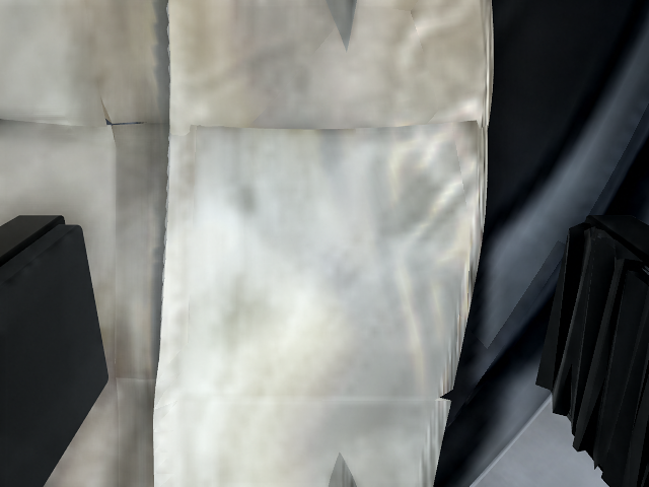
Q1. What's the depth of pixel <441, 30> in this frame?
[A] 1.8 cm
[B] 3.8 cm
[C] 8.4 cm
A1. [C] 8.4 cm

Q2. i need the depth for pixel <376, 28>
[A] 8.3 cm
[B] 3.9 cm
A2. [A] 8.3 cm

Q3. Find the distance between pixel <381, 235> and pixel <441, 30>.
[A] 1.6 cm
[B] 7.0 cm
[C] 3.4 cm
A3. [C] 3.4 cm

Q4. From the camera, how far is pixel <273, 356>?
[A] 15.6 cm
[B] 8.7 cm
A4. [B] 8.7 cm

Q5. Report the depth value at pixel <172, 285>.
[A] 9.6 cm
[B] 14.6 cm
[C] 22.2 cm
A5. [A] 9.6 cm

